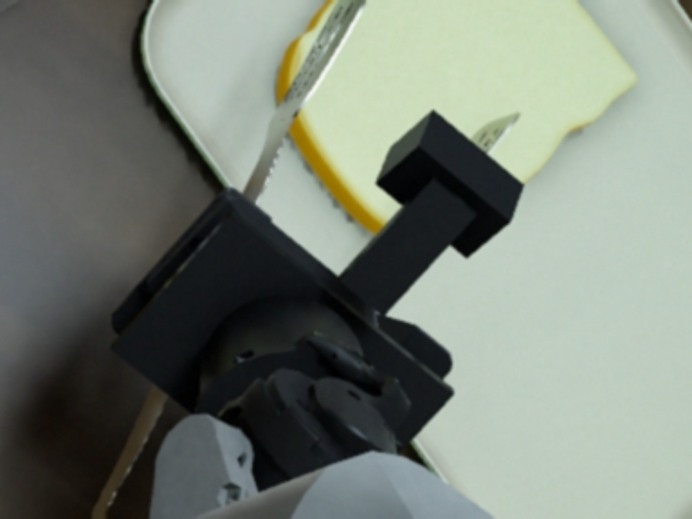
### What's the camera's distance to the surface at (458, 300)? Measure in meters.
1.42

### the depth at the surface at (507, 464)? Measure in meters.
1.42

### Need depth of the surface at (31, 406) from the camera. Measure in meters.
1.34

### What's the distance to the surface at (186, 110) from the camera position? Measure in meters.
1.39

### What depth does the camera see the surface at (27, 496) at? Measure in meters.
1.33

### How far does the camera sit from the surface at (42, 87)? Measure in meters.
1.37

